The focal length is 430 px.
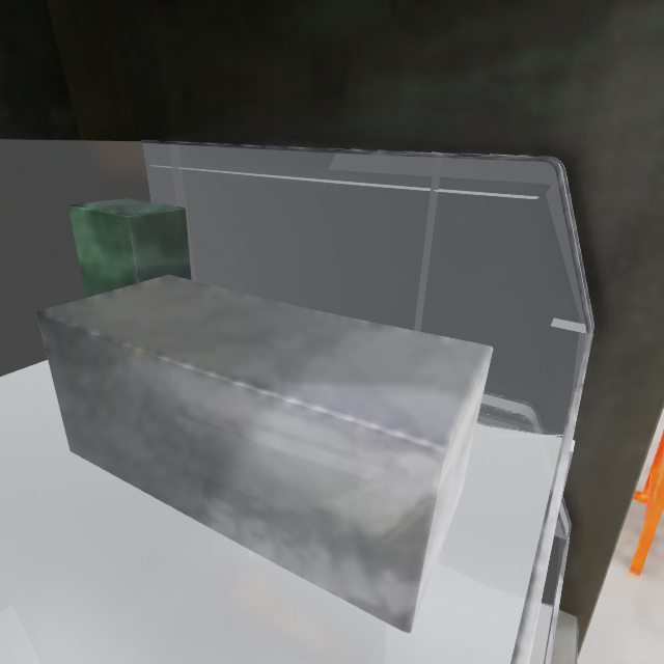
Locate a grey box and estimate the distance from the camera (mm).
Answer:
[304,408], 105 mm

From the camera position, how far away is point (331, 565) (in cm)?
12.0

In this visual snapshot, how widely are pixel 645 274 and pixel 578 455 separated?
90 mm

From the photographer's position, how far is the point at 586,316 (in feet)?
0.533

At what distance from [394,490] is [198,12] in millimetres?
247

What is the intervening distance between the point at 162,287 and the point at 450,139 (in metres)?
0.138

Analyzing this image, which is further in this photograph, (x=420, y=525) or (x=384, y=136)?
(x=384, y=136)

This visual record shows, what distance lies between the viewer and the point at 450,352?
13.4 cm

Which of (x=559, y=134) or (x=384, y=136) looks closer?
(x=559, y=134)

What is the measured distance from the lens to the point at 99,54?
264 mm

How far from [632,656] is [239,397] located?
64.38 inches

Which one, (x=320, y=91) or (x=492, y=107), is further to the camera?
(x=320, y=91)

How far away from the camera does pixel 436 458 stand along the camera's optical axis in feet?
0.298

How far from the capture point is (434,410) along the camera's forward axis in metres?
0.103

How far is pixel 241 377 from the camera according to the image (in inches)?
4.59

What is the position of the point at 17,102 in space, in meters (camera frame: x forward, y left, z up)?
(0.266, 0.196, 0.143)

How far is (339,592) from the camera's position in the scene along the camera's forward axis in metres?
0.122

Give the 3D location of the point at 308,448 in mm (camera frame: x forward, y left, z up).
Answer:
(109, 6, -30)
